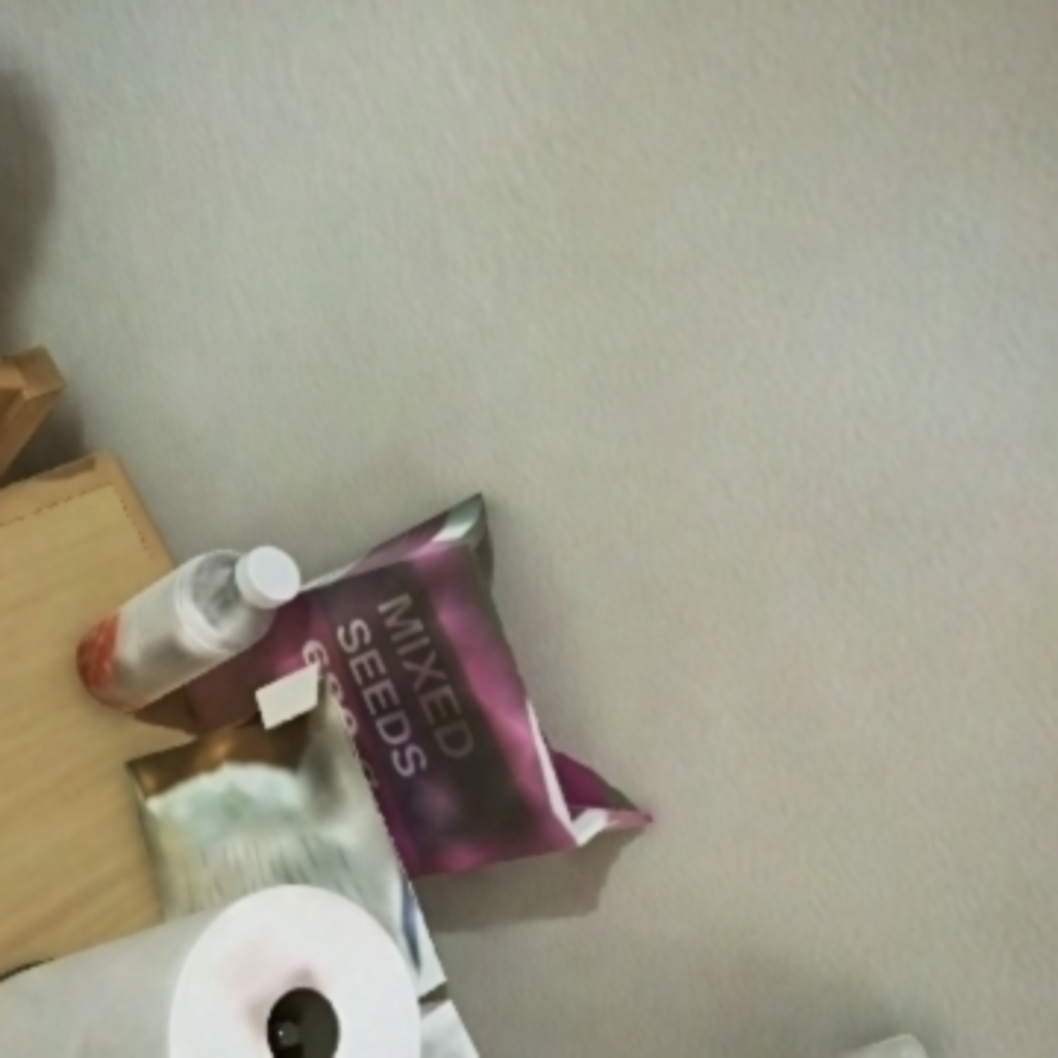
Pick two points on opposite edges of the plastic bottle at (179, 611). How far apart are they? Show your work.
True size ≈ 6.6 cm
Opposite edges: (159, 580), (216, 667)
Size in the image = sqrt((216 - 159)^2 + (667 - 580)^2) = 104 px
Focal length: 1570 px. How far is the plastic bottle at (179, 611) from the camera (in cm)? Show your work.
Depth = focal length * true size / size in the image = 1570 * 6.6 / 104 = 99.6 cm
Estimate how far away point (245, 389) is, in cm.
104.6
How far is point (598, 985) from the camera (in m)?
1.035
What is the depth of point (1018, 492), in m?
0.742
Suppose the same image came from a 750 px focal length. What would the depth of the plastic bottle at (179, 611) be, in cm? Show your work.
Depth = focal length * true size / size in the image = 750 * 6.6 / 104 = 47.6 cm
